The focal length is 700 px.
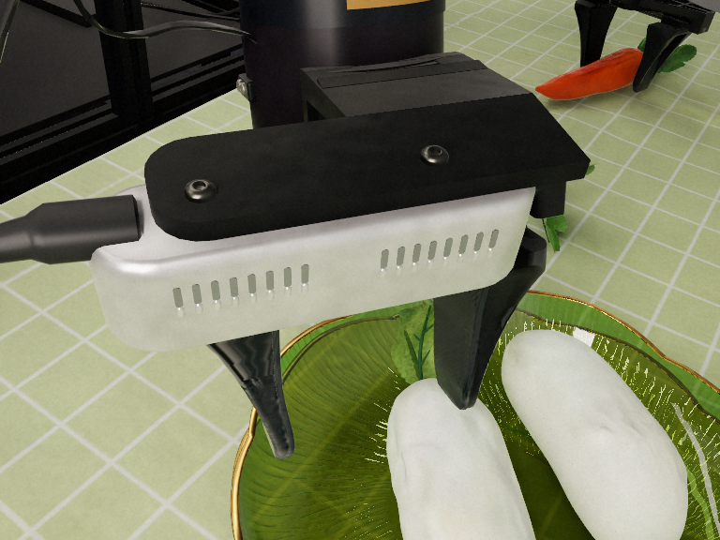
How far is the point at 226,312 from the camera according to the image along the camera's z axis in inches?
5.13

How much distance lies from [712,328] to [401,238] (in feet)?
1.341

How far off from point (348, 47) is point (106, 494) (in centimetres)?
26.6

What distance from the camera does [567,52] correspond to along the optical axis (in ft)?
2.695

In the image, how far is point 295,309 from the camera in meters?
0.136

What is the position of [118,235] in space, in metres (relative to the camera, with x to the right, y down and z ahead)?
(-0.041, -0.006, 0.120)

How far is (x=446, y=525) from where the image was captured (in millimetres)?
269

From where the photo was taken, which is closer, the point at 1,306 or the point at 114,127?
the point at 1,306

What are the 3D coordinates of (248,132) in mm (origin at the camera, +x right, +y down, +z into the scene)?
(-22, -27, 138)

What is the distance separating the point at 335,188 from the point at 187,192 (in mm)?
26

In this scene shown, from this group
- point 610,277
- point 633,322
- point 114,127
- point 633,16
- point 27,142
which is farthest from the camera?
point 633,16

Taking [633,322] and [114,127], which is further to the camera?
[114,127]

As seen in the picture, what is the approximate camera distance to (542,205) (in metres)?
0.236

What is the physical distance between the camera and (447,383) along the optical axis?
0.878 ft

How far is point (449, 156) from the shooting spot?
137mm

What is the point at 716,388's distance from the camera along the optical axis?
1.164 ft

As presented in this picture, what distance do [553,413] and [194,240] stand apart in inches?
9.68
